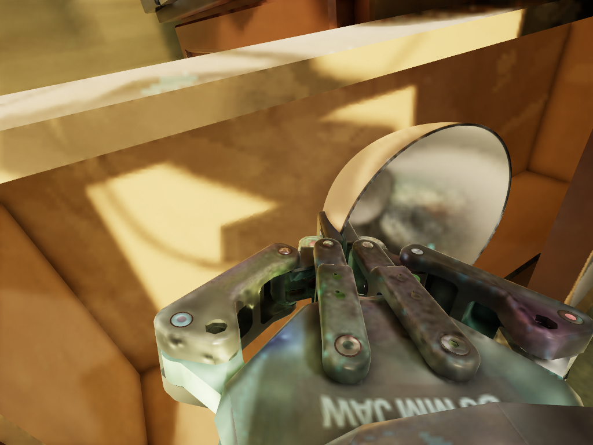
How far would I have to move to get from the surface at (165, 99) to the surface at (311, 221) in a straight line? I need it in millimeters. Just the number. 172
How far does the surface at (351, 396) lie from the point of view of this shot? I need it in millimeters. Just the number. 66
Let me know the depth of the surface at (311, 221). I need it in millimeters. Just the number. 238
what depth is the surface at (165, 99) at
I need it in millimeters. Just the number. 74
